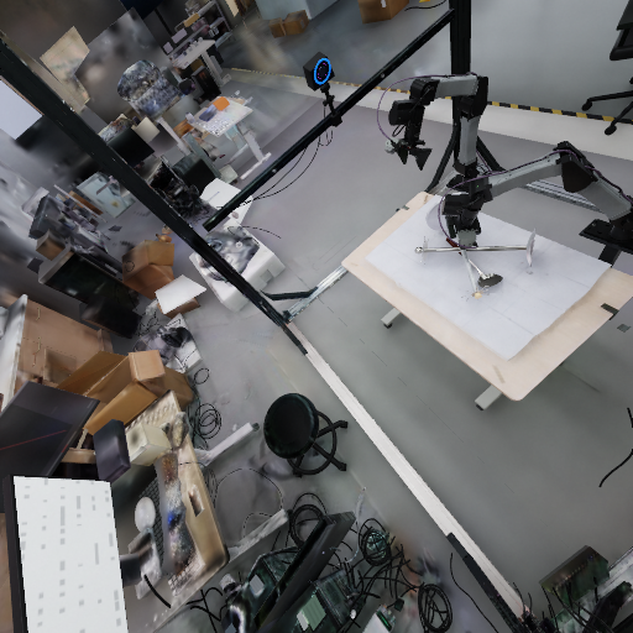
between the black stool at <292, 432> and the metal stand at <529, 256> which is further from camera
(1) the black stool
(2) the metal stand
=> 1
Estimate the camera's range to the spot at pixel <315, 260>.
(1) 869 cm
(2) 257 cm
(3) 386 cm
(4) 579 cm
=> 2
Determine whether the spot at pixel <292, 413> is positioned at a distance of less than 290 cm from the camera.
(1) Yes
(2) No
=> 1
